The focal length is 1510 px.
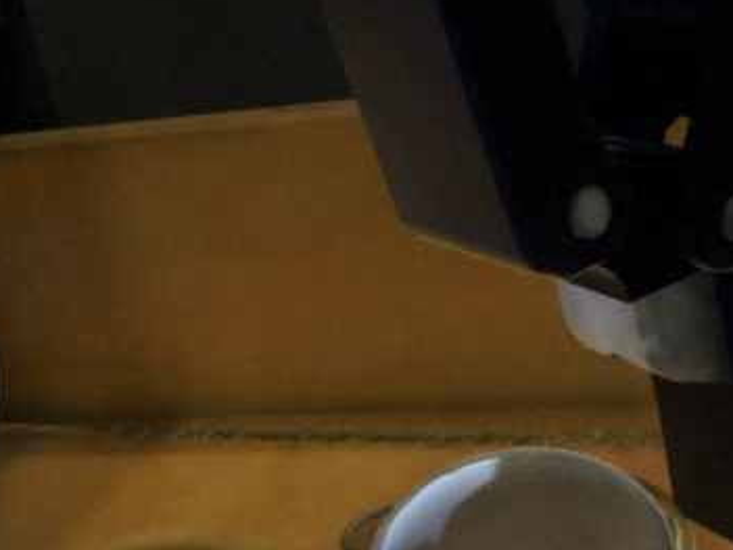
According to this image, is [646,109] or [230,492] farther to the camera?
[230,492]

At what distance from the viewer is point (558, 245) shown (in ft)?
0.472

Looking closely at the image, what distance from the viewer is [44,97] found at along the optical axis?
1.513ft

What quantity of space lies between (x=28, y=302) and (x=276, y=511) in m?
0.114

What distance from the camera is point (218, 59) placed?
0.551m

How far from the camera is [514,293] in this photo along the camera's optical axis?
1.253 ft

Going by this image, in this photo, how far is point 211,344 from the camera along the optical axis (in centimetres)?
42.3

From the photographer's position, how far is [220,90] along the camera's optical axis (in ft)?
1.808

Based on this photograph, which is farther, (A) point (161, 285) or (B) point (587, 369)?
(A) point (161, 285)

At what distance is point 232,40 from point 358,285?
19.2 centimetres

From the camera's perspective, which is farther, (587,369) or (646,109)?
(587,369)

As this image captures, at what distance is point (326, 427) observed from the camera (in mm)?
409

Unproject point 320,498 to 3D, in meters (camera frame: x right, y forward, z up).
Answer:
(-0.011, 0.372, -0.055)

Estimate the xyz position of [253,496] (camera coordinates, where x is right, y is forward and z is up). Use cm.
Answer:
(-2.8, 38.1, -5.6)

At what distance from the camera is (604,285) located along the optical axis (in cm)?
15.9
